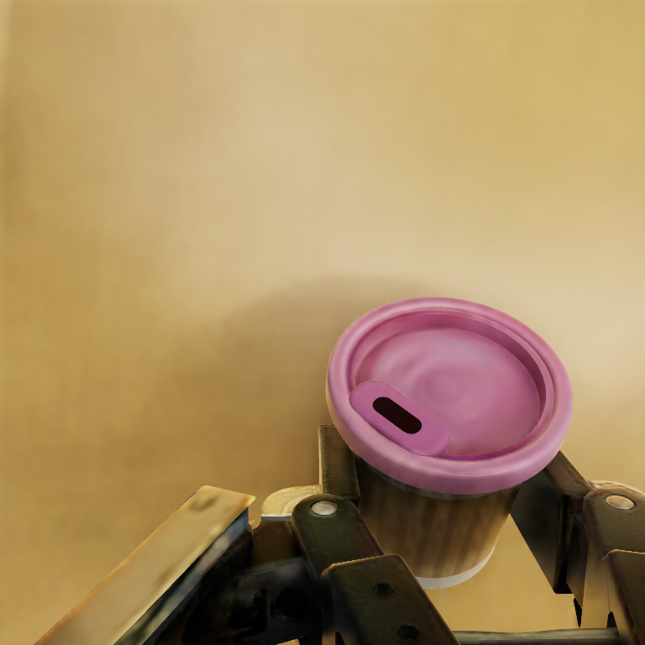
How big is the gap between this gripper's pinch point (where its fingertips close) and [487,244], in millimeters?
61

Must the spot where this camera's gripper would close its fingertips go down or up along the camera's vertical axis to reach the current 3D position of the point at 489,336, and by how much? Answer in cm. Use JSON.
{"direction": "up", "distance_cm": 3.0}

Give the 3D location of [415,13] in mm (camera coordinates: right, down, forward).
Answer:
(24, -81, 181)

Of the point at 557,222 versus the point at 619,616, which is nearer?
the point at 619,616

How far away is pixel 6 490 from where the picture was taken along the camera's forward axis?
191mm

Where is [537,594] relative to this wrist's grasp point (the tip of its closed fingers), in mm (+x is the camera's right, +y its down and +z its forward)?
(37, 46, 31)

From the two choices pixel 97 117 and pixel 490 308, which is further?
pixel 97 117

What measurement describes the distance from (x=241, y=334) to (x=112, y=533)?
0.067 meters

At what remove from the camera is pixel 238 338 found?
0.189m

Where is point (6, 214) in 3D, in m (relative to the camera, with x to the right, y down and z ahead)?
(-0.084, -0.029, 0.183)

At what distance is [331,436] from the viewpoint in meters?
0.157

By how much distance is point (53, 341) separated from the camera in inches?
7.36

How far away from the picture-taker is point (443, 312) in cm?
15.9

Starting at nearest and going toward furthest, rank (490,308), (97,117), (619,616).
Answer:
(619,616), (490,308), (97,117)

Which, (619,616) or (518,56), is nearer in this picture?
(619,616)

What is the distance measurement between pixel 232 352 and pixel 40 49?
0.093 metres

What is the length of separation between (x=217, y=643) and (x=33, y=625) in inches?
4.27

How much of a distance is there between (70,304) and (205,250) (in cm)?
3.9

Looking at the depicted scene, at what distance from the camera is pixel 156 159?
18.3 centimetres

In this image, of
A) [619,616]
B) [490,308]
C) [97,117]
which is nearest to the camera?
[619,616]

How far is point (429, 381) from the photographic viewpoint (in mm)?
148

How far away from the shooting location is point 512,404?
143 mm

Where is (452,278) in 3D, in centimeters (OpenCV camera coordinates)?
(3.6, -1.2, 19.0)

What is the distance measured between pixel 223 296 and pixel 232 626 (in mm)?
93

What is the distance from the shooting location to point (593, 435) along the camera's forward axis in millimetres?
196

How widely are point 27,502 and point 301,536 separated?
0.111m

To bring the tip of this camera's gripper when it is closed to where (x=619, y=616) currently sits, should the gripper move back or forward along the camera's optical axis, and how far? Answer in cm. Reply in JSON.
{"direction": "back", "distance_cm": 7.7}
